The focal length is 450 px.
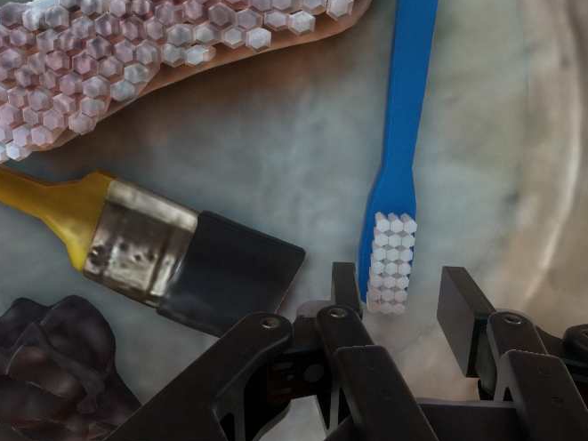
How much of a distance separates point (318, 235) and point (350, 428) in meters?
0.125

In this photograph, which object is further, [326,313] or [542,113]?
[542,113]

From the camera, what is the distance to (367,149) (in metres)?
0.194

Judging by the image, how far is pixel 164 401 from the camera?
0.303ft

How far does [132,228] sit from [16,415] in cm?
9.5

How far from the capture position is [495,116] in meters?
0.188

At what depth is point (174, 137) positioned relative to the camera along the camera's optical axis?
0.195 metres

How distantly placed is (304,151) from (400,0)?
0.228 ft

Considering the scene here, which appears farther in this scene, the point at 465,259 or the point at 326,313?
the point at 465,259

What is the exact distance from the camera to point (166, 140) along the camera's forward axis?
19.6 centimetres

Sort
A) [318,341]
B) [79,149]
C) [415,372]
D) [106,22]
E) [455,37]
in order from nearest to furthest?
[318,341]
[106,22]
[455,37]
[79,149]
[415,372]

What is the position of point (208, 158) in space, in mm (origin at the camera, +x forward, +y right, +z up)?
(198, -37, 27)

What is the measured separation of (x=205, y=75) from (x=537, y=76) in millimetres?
136

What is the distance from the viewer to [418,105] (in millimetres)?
179

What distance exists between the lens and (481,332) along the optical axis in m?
0.131

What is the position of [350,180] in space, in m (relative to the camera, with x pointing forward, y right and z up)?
(0.199, 0.025, 0.018)

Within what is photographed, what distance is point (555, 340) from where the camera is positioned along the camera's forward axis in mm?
124
